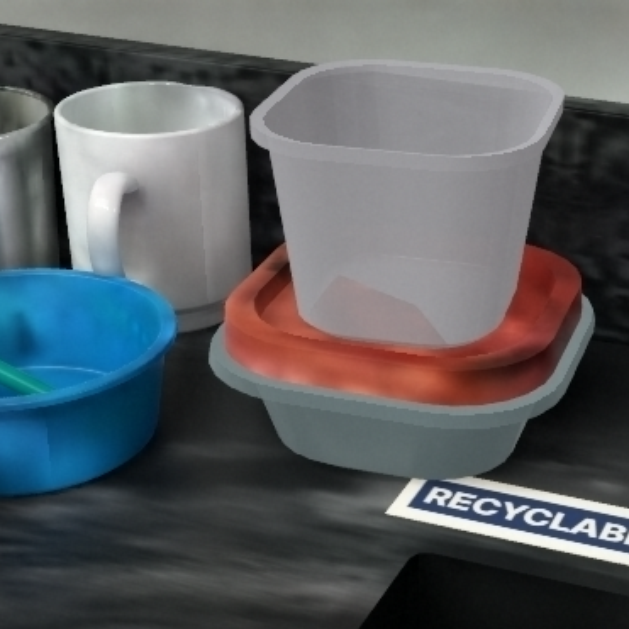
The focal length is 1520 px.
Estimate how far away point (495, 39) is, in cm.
64.3
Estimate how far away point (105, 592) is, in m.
0.494
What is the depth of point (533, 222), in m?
0.657
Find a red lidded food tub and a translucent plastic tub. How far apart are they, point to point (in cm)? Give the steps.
Red lidded food tub: pixel (548, 314), depth ≈ 55.8 cm
Translucent plastic tub: pixel (399, 141), depth ≈ 60.0 cm
Difference in the image plane ≈ 9.1 cm
Depth difference = 60.0 - 55.8 = 4.2 cm
Distance = sqrt(difference in the image plane^2 + depth difference^2) = sqrt(9.1^2 + 4.2^2) = 10.0 cm
